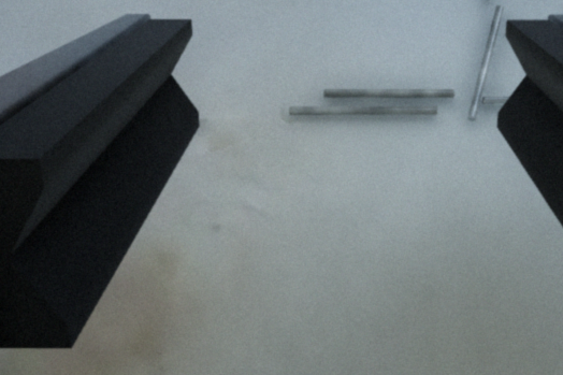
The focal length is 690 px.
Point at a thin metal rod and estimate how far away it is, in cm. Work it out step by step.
Location: (427, 94)
Edges: (323, 93), (454, 93)
Apparent span = 454 - 323 = 131 px
Actual span: about 4.4 cm
Depth = focal length * actual span / apparent span = 690 * 4.4 / 131 = 23.2 cm
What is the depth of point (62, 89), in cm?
8.0
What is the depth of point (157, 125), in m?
0.109
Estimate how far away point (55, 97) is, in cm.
7.7
